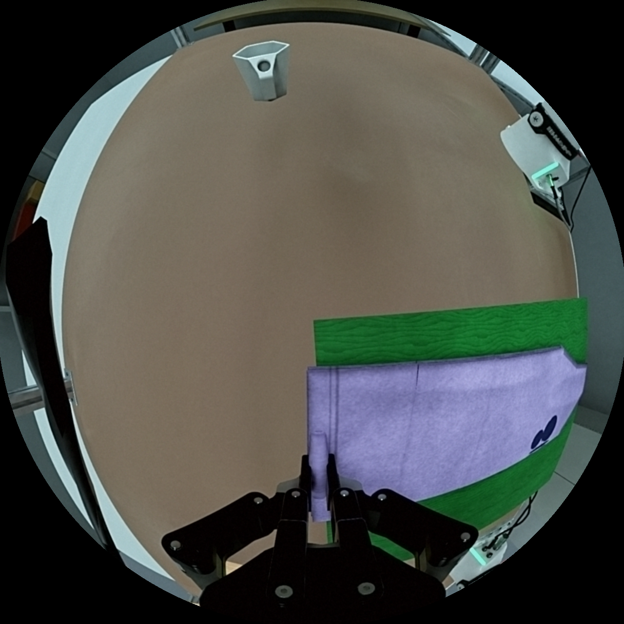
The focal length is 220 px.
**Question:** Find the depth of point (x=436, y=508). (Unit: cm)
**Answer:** 14.0 cm

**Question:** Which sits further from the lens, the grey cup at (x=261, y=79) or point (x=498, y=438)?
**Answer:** the grey cup at (x=261, y=79)

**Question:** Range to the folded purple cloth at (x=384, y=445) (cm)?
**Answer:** 13.2 cm

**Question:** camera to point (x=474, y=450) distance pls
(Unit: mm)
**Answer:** 133 mm

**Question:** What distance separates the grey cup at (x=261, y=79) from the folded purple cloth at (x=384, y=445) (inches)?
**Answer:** 17.4 in

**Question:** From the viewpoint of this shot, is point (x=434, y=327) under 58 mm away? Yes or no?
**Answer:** no

